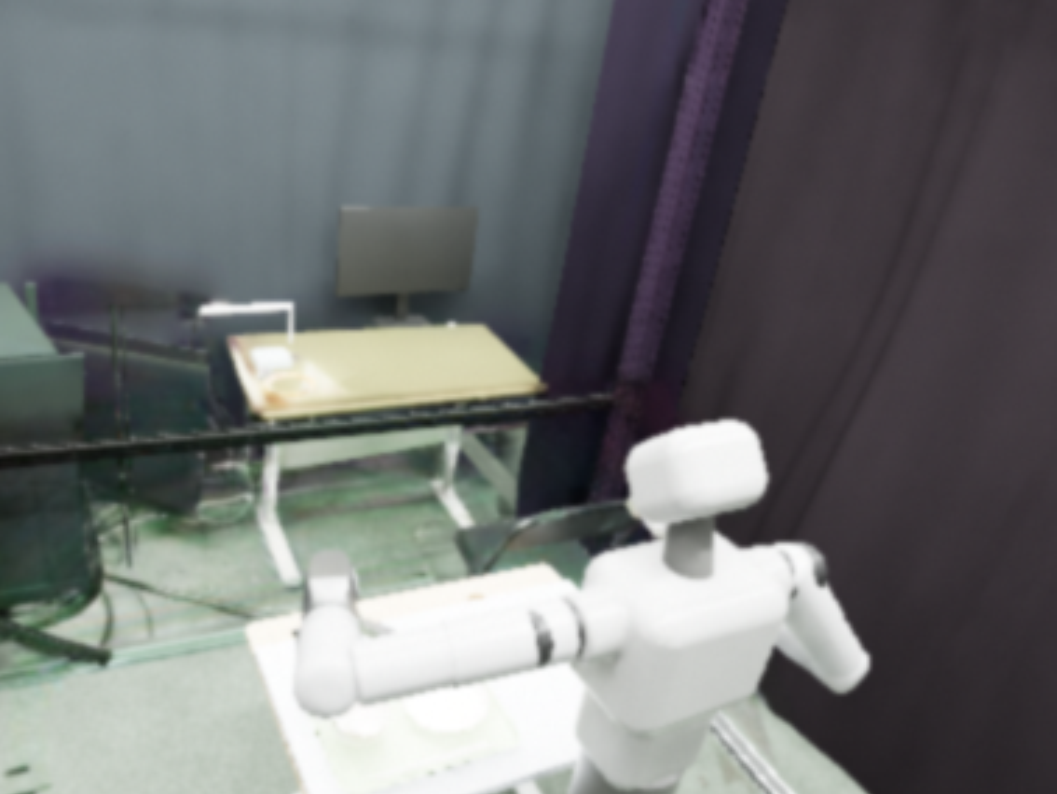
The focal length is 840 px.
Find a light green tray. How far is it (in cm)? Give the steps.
Location: (493, 728)
Opposite edges: (324, 756), (514, 723)
Size in pixels = sqrt((514 - 324)^2 + (756 - 723)^2) = 193 px
True size ≈ 38.0 cm
Distance = focal length * true size / size in pixels = 840 * 38.0 / 193 = 165.4 cm
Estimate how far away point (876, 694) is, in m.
2.27
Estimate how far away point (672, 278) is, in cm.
261.0
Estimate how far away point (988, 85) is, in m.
1.87
